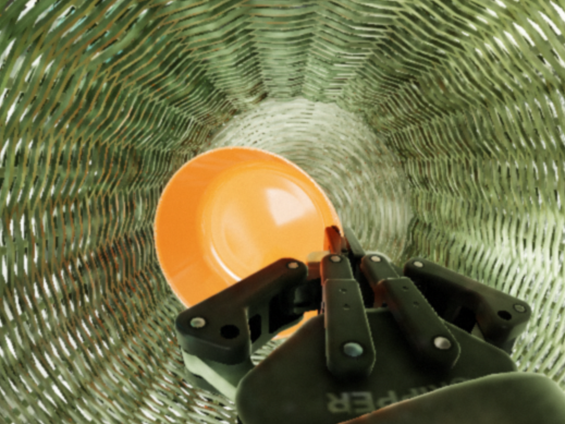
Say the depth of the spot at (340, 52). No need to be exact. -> 5in
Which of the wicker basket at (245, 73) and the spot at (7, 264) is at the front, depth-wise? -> the spot at (7, 264)
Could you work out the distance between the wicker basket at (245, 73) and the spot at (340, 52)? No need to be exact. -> 2in
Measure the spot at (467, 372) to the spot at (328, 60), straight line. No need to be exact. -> 6in
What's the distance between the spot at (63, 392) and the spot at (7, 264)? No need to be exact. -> 2in
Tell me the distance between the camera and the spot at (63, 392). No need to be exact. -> 3in
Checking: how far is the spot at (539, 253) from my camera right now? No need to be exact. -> 4in
